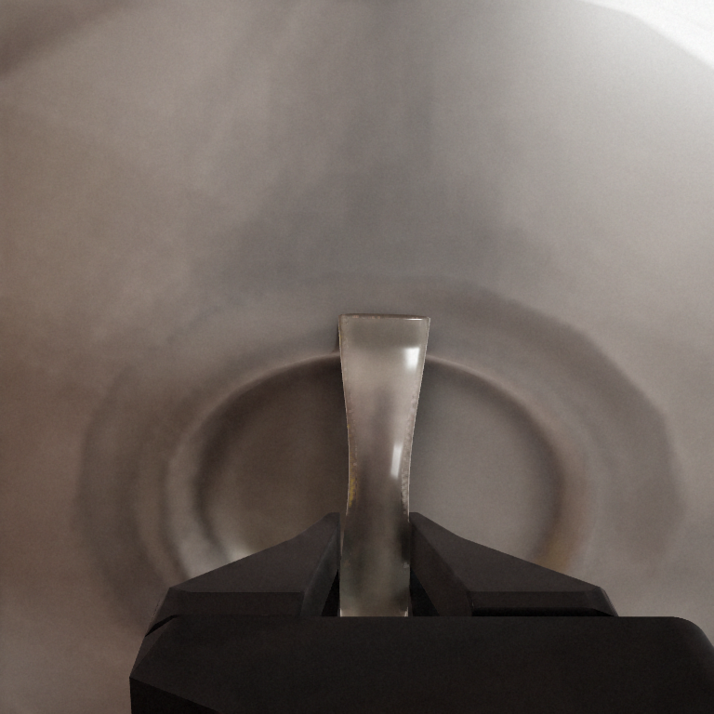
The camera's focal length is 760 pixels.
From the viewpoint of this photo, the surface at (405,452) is 15.1 cm away.
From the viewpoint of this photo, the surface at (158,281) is 14.3 cm away.
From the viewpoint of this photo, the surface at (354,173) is 13.1 cm away.
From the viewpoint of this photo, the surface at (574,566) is 18.6 cm away.
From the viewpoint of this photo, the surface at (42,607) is 19.3 cm away.
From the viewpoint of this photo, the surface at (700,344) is 14.7 cm away.
